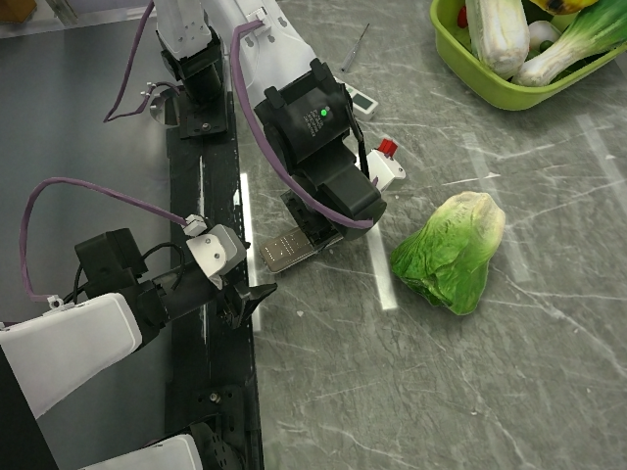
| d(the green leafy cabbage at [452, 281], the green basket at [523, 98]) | 0.357 meters |
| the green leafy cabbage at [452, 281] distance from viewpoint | 0.495 meters |
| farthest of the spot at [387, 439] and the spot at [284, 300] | The spot at [284, 300] |
